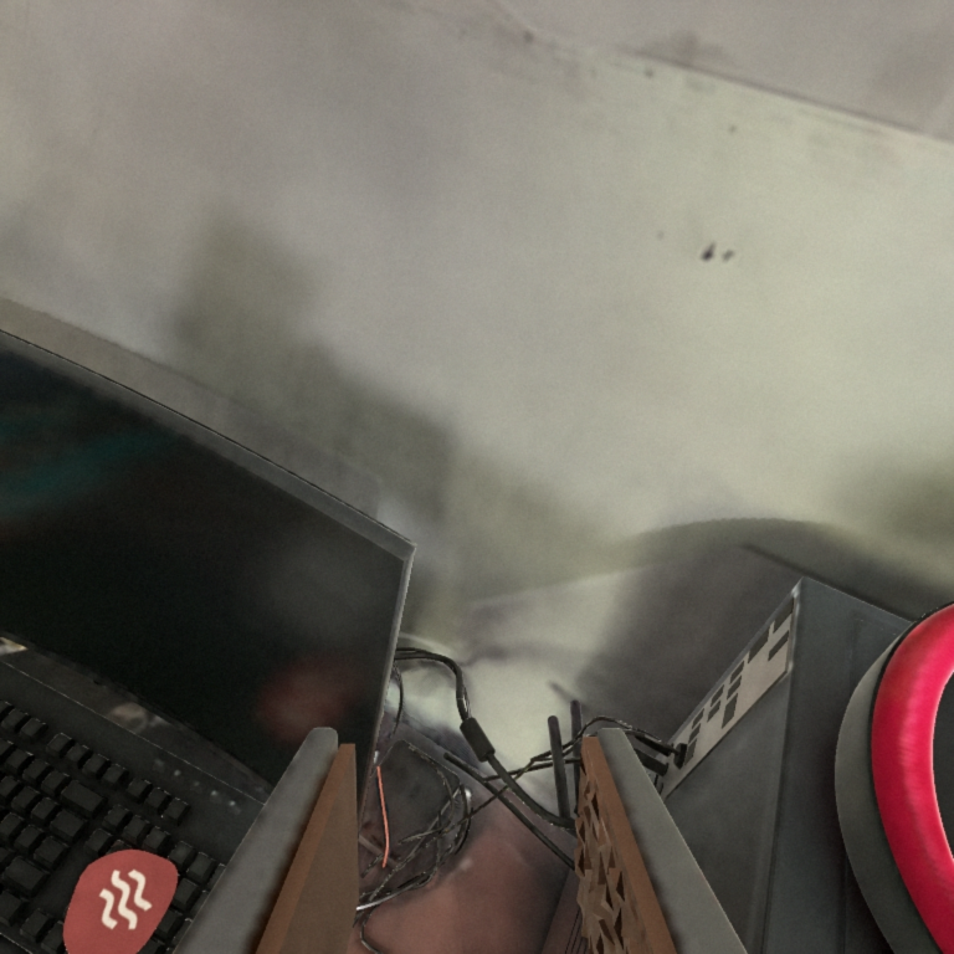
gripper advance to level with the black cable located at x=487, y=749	0.29 meters.
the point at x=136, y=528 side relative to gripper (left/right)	Left.
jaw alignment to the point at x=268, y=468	Left by 0.10 meters and up by 0.03 meters.
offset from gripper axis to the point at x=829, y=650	Right by 0.14 meters and down by 0.04 meters.
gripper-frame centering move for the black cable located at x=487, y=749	Right by 0.01 meters and down by 0.17 meters.
